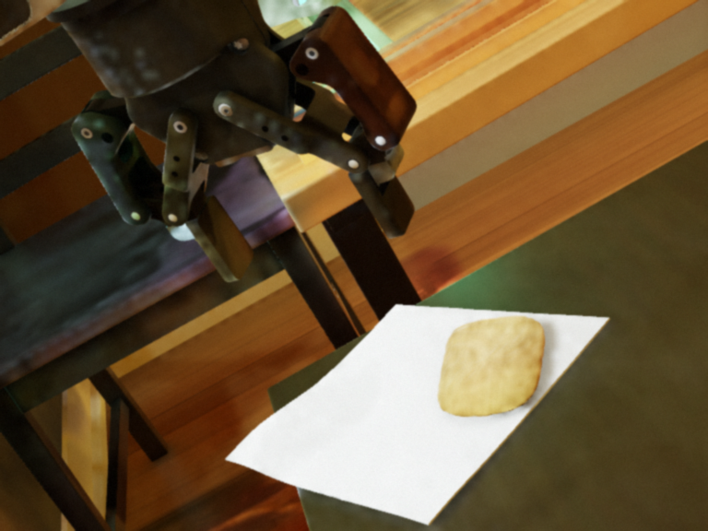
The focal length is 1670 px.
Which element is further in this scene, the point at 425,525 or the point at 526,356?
the point at 526,356

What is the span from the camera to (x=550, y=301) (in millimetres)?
986

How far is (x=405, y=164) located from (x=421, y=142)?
0.80 inches

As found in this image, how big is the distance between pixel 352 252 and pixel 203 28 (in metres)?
0.87

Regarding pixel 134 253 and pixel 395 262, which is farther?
pixel 134 253

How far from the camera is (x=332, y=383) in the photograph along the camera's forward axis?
102.2cm

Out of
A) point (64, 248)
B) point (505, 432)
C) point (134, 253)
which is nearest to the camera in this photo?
point (505, 432)

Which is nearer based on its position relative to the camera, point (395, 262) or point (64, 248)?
point (395, 262)

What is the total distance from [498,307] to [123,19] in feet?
1.36

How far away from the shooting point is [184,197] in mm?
741

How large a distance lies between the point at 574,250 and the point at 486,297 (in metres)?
0.06

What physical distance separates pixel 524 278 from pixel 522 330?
7.4cm

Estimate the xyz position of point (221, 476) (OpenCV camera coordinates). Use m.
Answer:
(-0.205, 0.326, 2.582)

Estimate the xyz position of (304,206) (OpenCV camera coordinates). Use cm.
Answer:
(-3.6, -4.3, 122.6)

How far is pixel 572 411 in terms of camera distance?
0.88m

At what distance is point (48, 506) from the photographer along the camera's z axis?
247.1cm

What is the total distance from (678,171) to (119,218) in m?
1.42

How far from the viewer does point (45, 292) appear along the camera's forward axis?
2.26 m

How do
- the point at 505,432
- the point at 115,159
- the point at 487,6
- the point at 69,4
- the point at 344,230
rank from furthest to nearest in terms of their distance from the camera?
the point at 344,230, the point at 487,6, the point at 505,432, the point at 115,159, the point at 69,4

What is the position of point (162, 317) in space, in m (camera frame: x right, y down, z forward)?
(-0.244, 0.067, 2.129)

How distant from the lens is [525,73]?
4.027ft

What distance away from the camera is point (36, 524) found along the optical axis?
7.790ft

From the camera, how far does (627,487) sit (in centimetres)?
80.2
